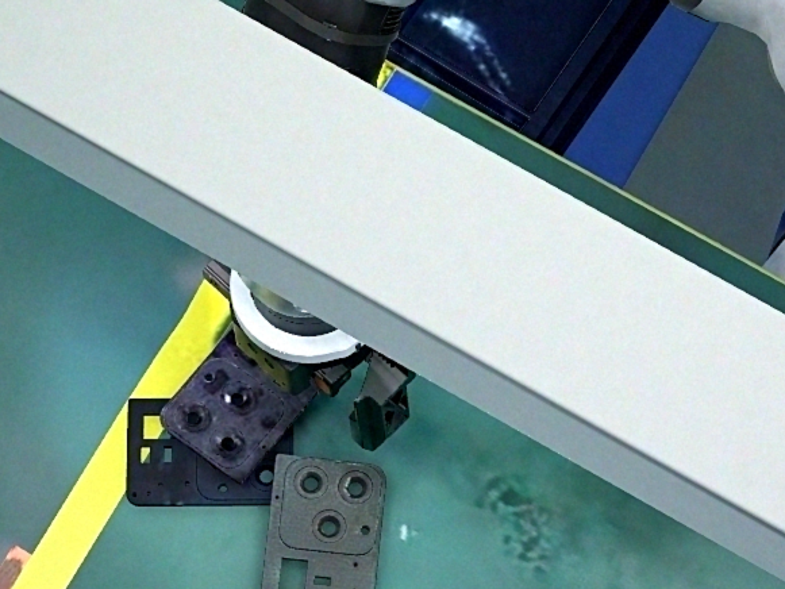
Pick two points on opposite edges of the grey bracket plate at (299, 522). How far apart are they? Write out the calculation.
True span ≈ 5.0 cm
Edge pixels: (267, 534), (379, 546)
Apparent span = √((379 − 267)² + (546 − 534)²) = 113 px
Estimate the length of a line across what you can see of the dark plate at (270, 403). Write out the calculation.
True span ≈ 5.1 cm
Edge pixels: (197, 368), (279, 438)
Apparent span = √((279 − 197)² + (438 − 368)²) = 108 px
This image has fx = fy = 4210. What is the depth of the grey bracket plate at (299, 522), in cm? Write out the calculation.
Depth = focal length × true span / apparent span = 4210 × 5.0 / 113 = 186.3 cm
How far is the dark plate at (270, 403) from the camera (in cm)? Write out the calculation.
Depth = focal length × true span / apparent span = 4210 × 5.1 / 108 = 198.8 cm
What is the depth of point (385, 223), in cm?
83.9
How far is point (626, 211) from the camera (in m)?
1.93
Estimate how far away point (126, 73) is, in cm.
84.9
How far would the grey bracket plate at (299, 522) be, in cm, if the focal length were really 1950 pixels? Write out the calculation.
Depth = focal length × true span / apparent span = 1950 × 5.0 / 113 = 86.3 cm
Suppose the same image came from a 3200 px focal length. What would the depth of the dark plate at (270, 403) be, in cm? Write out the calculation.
Depth = focal length × true span / apparent span = 3200 × 5.1 / 108 = 151.1 cm
